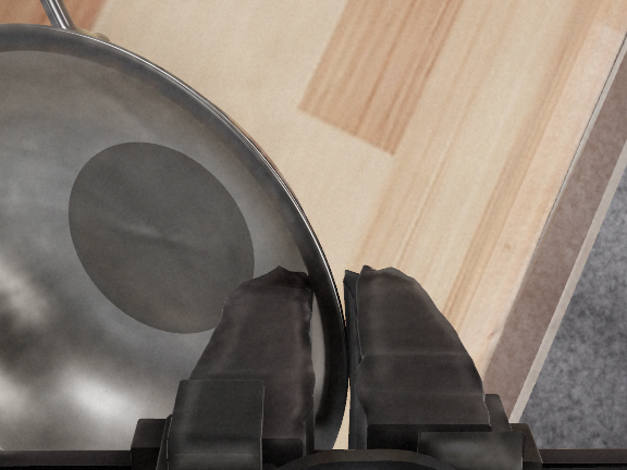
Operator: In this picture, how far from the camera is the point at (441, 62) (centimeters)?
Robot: Roughly 27.0 centimeters
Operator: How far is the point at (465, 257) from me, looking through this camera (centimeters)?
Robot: Roughly 26.8 centimeters
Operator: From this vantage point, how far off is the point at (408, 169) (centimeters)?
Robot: Roughly 26.7 centimeters
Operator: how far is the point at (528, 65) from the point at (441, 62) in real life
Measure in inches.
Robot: Roughly 1.0 inches
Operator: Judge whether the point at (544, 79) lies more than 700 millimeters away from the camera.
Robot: No
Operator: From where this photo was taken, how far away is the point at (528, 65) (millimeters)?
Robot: Roughly 275 millimeters
